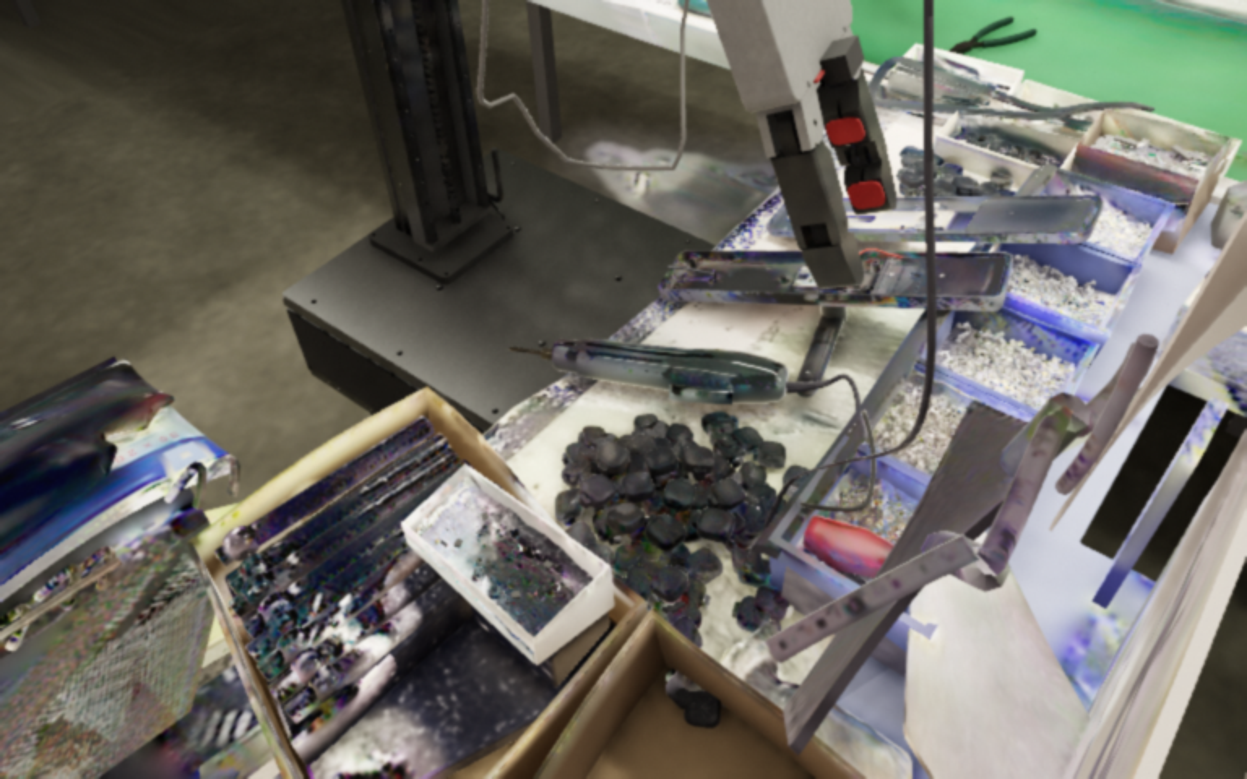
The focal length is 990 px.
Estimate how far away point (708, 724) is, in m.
0.727
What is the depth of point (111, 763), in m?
0.973
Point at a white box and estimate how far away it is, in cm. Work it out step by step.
Pixel: (509, 559)
Endpoints: (470, 604), (548, 521)
Apparent size = sqrt((548 - 470)^2 + (604 - 521)^2) = 114 px
True size ≈ 8.2 cm
Distance = focal length * true size / apparent size = 990 * 8.2 / 114 = 71.2 cm
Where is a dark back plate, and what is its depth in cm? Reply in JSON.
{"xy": [1061, 216], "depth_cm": 96.0}
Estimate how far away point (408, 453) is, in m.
0.828
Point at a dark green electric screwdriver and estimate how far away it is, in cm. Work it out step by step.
Pixel: (742, 375)
Endpoints: (552, 363), (785, 382)
Apparent size = sqrt((785 - 552)^2 + (382 - 363)^2) = 234 px
True size ≈ 22.8 cm
Distance = focal length * true size / apparent size = 990 * 22.8 / 234 = 96.5 cm
